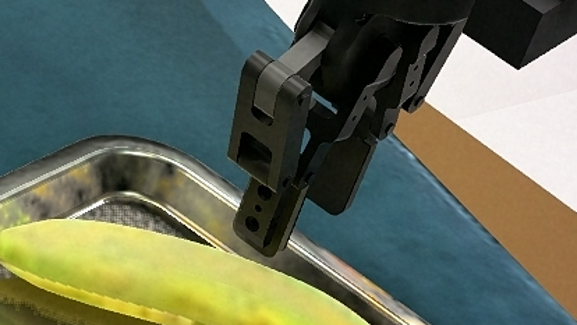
point (470, 197) → the yellow banana at (89, 250) length	3 ft
point (342, 110) z-depth	4 ft
the yellow banana at (89, 250) depth (from camera)	4 ft
point (409, 133) depth (from camera)	7 ft
depth reading for point (499, 215)	7 ft
distance point (328, 76) to point (499, 215)	3 ft
nearest to cam (point (31, 134)|point (470, 197))	Point (31, 134)
point (400, 27) z distance from camera	4 ft
